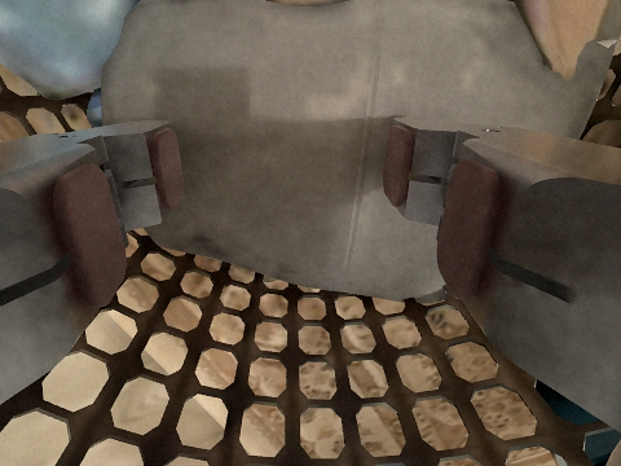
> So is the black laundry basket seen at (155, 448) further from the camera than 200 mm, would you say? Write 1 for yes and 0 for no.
0
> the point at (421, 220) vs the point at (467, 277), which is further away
The point at (421, 220)
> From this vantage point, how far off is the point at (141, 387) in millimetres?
Around 468 mm
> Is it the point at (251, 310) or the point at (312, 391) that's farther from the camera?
The point at (312, 391)
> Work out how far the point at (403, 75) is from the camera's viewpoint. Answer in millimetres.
Around 160 mm
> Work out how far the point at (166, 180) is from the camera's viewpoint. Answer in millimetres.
Around 117 mm
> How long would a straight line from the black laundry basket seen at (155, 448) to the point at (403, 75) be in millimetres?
Around 200 mm
